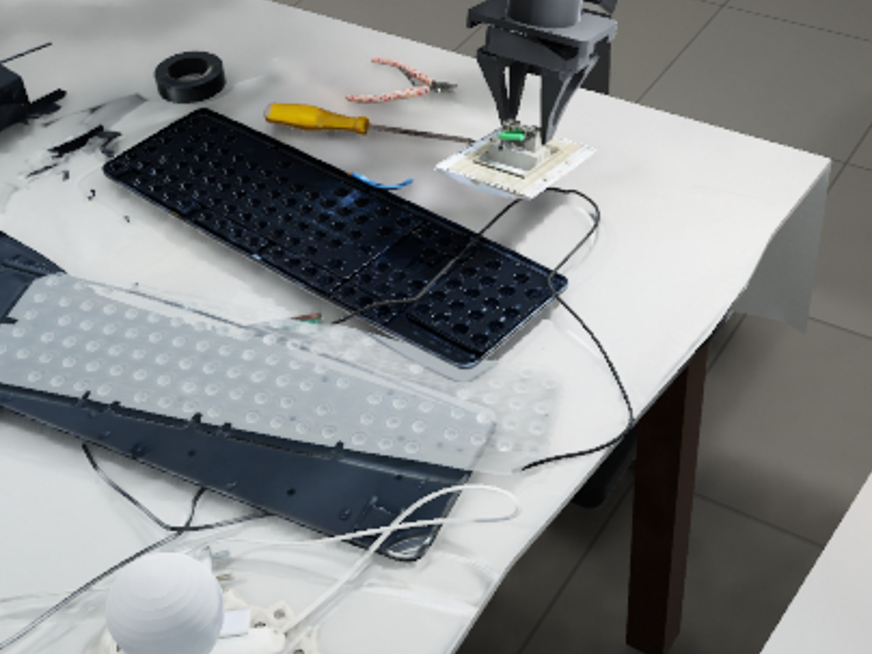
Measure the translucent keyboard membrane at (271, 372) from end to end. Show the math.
True size: about 42.1 cm
Opposite edges: (15, 322), (552, 428)
Size in the image = sqrt((552 - 15)^2 + (428 - 322)^2) = 547 px
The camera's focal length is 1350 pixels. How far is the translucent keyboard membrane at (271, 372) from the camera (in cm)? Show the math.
Depth = focal length * true size / size in the image = 1350 * 42.1 / 547 = 103.9 cm
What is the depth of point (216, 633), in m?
0.723
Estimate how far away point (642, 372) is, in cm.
99.2
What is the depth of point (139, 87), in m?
1.329
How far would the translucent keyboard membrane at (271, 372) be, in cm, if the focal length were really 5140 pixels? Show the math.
Depth = focal length * true size / size in the image = 5140 * 42.1 / 547 = 395.6 cm
